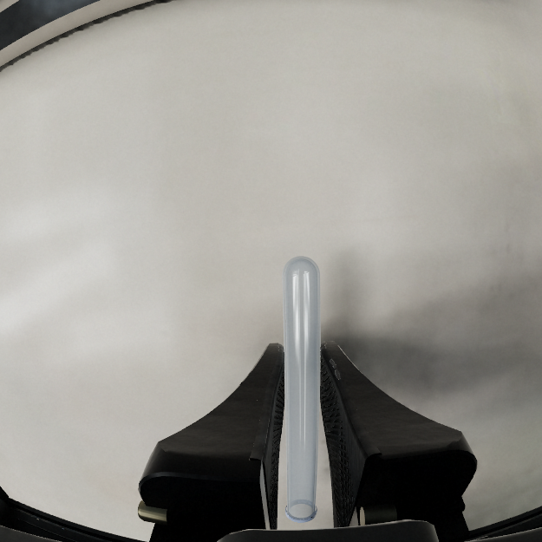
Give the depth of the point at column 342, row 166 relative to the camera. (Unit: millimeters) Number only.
124
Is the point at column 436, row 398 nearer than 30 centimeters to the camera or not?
yes
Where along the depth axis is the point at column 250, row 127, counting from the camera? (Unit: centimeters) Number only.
12.4
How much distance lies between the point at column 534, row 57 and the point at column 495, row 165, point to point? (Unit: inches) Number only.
3.2
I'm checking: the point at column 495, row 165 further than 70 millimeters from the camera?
yes
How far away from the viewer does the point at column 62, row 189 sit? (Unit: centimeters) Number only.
13.1
